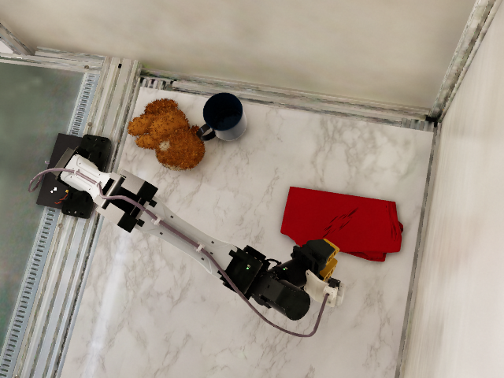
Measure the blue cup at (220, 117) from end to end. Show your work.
Physical size: about 10.5 cm
Edge pixels: (220, 93), (221, 139)
Size in pixels = sqrt((221 - 220)^2 + (139 - 93)^2) = 46 px
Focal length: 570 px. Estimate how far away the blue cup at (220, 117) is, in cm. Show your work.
Depth = focal length * physical size / size in pixels = 570 * 10.5 / 46 = 130.1 cm
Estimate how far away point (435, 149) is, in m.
1.275
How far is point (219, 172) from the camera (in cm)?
132.0
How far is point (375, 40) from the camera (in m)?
1.077
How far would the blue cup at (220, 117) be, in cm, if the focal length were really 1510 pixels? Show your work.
Depth = focal length * physical size / size in pixels = 1510 * 10.5 / 46 = 344.7 cm
